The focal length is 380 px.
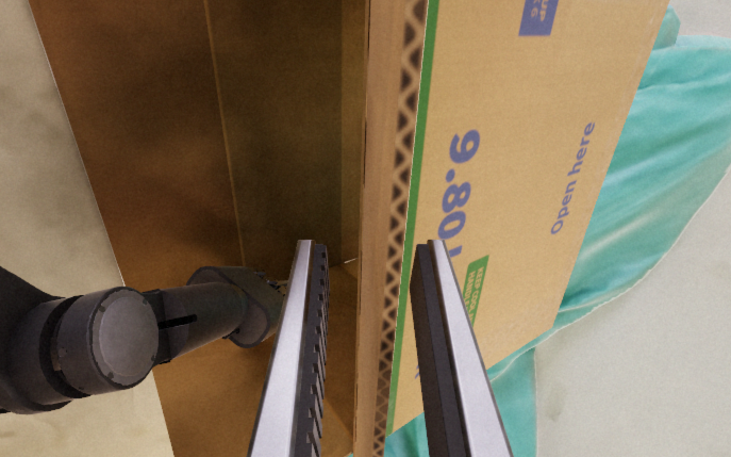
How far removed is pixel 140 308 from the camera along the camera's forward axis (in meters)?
0.219

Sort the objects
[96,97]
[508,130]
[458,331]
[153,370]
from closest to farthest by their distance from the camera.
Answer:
1. [458,331]
2. [508,130]
3. [96,97]
4. [153,370]

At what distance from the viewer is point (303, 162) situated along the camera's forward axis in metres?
0.518

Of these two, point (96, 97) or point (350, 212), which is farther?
point (350, 212)

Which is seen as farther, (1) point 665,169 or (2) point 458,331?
(1) point 665,169

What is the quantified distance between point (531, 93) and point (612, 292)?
0.739 meters

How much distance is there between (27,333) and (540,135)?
1.165 ft

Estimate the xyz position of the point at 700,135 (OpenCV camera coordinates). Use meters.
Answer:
(0.533, -0.147, 0.615)

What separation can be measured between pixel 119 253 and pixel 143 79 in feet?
0.632

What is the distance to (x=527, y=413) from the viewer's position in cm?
111.7

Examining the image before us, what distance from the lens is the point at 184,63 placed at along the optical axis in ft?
1.258

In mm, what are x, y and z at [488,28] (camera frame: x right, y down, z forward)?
(72, -118, 223)

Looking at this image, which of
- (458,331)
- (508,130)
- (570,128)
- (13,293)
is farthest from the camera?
(570,128)

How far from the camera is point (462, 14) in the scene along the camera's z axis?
207 millimetres

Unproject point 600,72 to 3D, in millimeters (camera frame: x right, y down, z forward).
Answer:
(194, -129, 316)

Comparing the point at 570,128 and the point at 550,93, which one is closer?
the point at 550,93

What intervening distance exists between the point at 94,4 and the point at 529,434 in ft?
4.258

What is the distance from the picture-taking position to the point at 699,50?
0.621 metres

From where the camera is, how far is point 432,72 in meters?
0.212

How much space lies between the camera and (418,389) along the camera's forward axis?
366 millimetres

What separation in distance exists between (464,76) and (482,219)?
4.76 inches

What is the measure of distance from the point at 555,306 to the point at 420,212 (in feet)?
1.071

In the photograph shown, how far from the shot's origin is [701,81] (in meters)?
0.611
